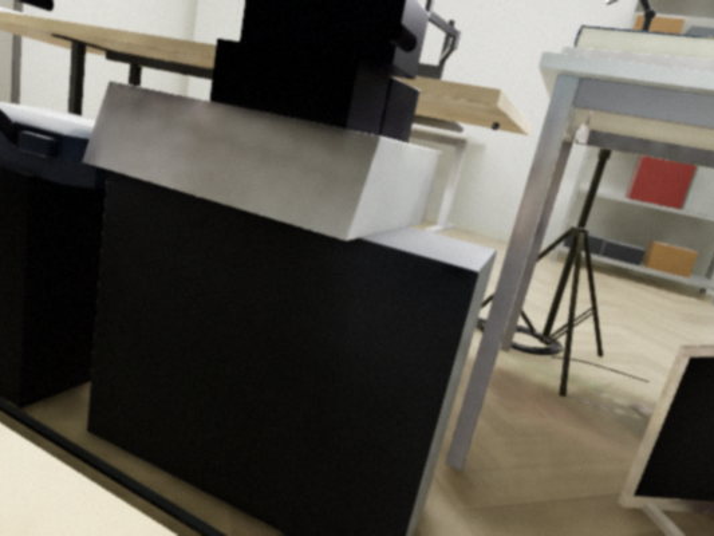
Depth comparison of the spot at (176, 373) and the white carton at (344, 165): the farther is the spot at (176, 373).
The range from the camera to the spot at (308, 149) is 0.574 m.
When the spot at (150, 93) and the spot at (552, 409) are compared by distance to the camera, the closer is the spot at (150, 93).
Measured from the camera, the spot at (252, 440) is 0.681 m away.
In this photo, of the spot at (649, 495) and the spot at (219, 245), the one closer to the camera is the spot at (219, 245).
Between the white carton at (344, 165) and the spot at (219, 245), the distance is 0.210 m.
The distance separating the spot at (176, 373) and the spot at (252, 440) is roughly 0.148 m.
